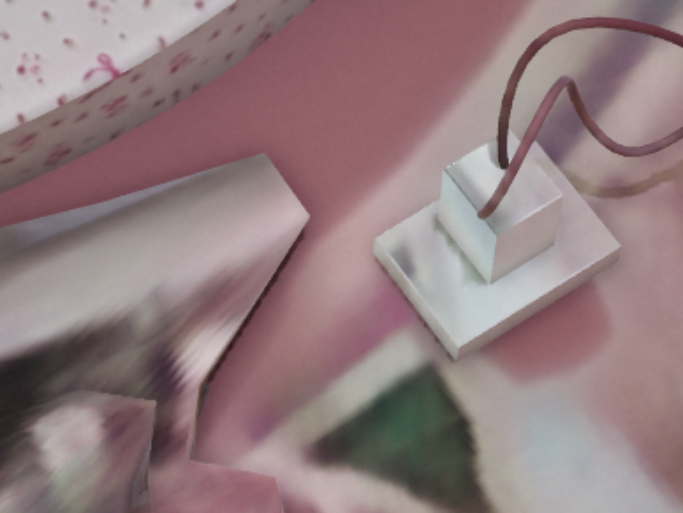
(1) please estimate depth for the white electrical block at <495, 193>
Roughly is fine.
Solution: 1.3 m
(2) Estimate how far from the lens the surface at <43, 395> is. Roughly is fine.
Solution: 1.3 m
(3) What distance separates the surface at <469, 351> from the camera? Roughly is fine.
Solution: 1.4 m
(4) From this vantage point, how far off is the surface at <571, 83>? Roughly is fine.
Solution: 1.3 m
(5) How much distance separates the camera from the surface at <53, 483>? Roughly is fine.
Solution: 1.3 m
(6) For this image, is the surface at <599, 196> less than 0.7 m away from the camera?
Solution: No
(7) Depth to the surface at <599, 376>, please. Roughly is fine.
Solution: 1.4 m
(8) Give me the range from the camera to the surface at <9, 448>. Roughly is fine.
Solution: 1.3 m
